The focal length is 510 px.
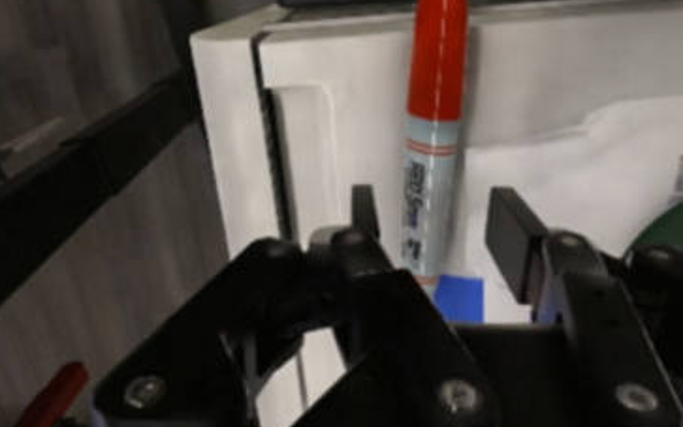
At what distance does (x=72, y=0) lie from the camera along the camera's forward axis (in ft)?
3.596

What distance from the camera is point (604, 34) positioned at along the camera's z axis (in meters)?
0.193

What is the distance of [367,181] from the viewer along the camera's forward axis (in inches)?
8.66

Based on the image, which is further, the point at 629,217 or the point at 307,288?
the point at 629,217

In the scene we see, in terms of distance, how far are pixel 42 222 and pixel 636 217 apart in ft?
1.607

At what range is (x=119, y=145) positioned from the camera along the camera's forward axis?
0.648 metres

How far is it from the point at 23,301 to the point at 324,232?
5.211 feet

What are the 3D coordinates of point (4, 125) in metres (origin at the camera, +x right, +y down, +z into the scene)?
(-0.820, -0.223, 1.217)

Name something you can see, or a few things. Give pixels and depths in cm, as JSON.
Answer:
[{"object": "marker", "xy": [428, 147], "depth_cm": 19.3}]

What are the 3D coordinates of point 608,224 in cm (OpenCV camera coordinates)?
(11.9, 0.3, 22.8)

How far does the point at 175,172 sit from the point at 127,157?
24.70 inches

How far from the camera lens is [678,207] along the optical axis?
0.719 feet

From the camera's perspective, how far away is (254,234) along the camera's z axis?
0.774ft

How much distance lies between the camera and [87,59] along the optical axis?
1151 mm

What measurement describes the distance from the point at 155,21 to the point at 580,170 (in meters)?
1.123

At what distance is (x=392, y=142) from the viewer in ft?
0.696
